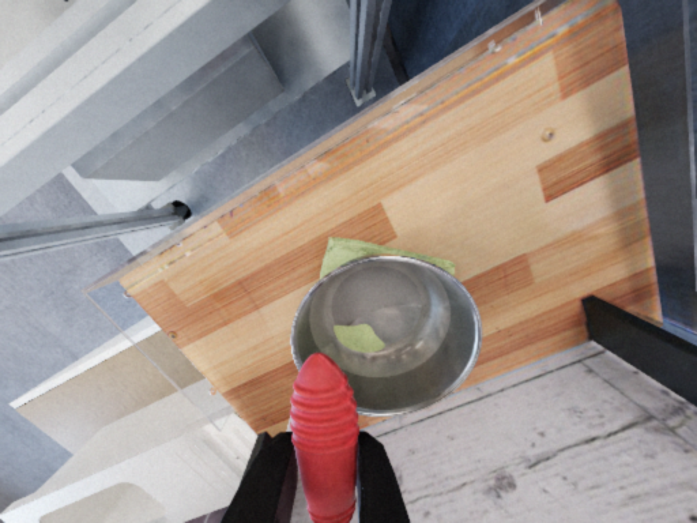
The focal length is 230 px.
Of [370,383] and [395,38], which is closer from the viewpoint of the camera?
[370,383]

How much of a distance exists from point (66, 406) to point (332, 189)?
1.995ft

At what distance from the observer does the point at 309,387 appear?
74 millimetres

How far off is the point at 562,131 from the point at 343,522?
255mm

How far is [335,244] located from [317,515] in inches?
5.57

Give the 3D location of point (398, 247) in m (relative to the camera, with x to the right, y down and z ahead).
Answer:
(0.040, -0.011, 0.183)

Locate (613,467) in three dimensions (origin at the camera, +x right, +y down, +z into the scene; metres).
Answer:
(0.164, 0.127, 0.141)

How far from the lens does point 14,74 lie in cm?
15.2

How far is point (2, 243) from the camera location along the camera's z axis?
32.0 cm

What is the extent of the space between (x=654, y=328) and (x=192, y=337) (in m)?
0.352

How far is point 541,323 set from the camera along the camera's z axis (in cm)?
20.4

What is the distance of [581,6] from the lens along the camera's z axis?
137 mm

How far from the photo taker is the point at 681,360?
13.9cm

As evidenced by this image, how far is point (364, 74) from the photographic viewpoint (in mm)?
443

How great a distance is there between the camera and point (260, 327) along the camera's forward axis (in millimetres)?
206

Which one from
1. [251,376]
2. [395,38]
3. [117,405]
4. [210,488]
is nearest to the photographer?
[251,376]

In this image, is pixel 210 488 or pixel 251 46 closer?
pixel 210 488
